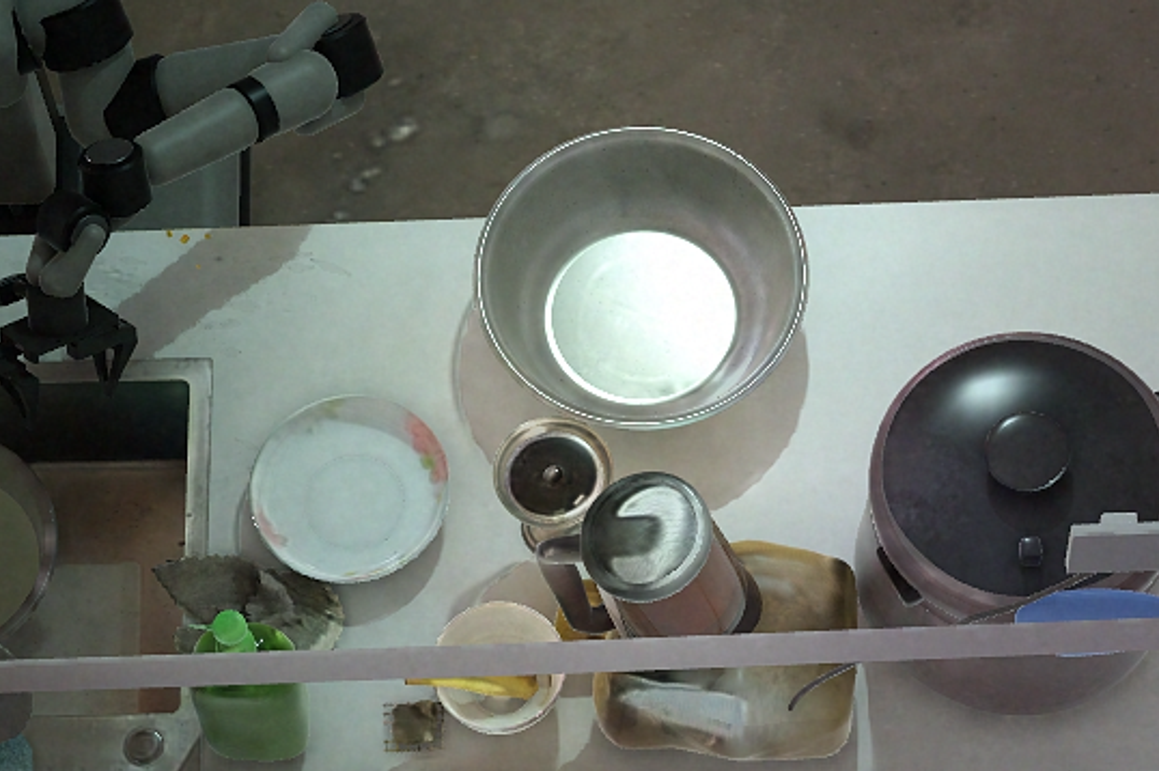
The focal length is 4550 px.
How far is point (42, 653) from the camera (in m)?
4.64
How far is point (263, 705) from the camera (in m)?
4.21
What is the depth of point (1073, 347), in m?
4.21
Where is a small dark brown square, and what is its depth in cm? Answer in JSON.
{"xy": [419, 729], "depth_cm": 437.6}
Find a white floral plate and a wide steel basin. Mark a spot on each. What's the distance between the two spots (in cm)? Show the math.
White floral plate: at (343, 466), depth ≈ 449.2 cm
Wide steel basin: at (683, 263), depth ≈ 457.0 cm
Difference across the image ≈ 39.3 cm
Depth difference = 457.0 − 449.2 = 7.8 cm
Straight-line distance = √(difference across the image² + depth difference²) = √(39.3² + 7.8²) = 40.1 cm
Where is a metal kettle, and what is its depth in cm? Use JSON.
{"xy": [699, 591], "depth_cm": 414.0}
